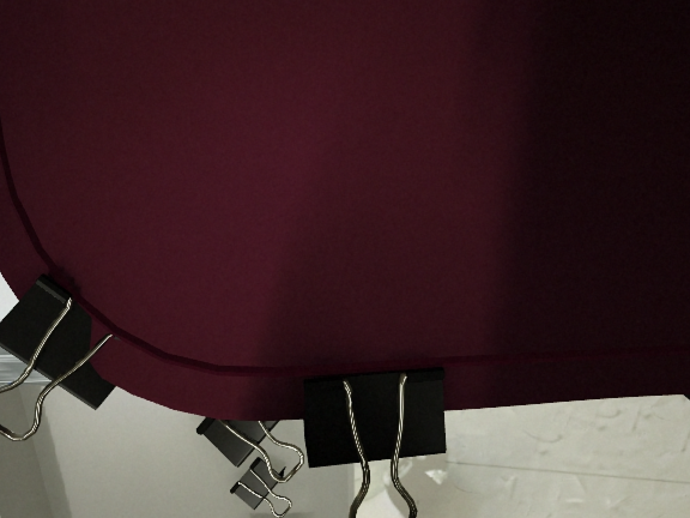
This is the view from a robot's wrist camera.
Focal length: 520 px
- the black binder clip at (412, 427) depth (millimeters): 78
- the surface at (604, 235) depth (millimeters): 80
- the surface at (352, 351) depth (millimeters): 79
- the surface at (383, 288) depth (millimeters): 79
